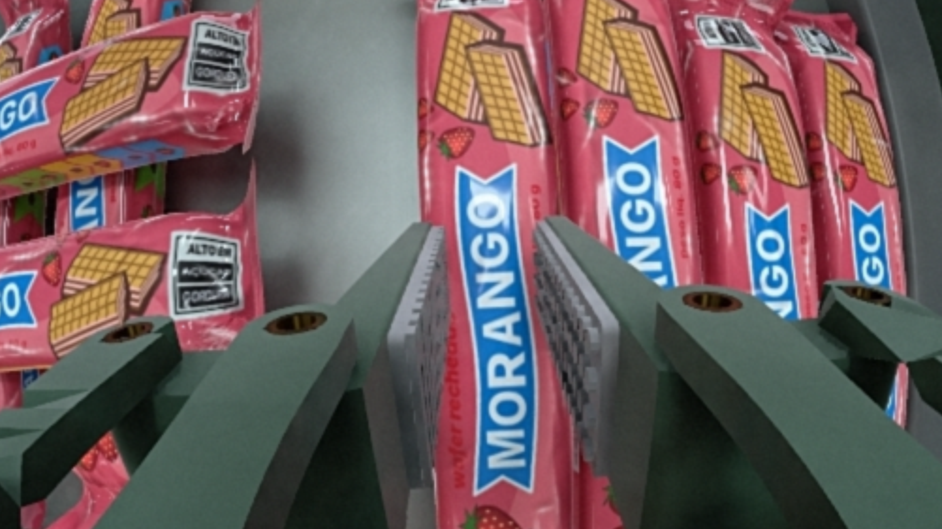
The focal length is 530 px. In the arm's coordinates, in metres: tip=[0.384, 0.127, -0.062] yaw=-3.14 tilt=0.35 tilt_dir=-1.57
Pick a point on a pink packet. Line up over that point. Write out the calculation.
Pink packet: pixel (59, 115)
Spot straight below the gripper: (489, 277)
Gap right in the picture ≈ -0.129 m
Gap up in the picture ≈ 0.057 m
Picture right, in the arm's axes = (cos(yaw), sin(yaw)) = (cos(-3.14), sin(-3.14)) = (-1.000, -0.002)
Picture up, in the arm's axes = (-sin(yaw), cos(yaw)) = (0.002, -1.000)
Move = gap right × picture right + gap up × picture up = -0.129 × (-1.000, -0.002) + 0.057 × (0.002, -1.000) = (0.129, -0.057) m
Goal = tip + move = (0.384, 0.127) + (0.129, -0.057) = (0.513, 0.070) m
Distance to move = √(0.129² + (-0.057)²) = 0.141 m
Already lined up (within 0.02 m)? 0.141 ≥ 0.02, so no
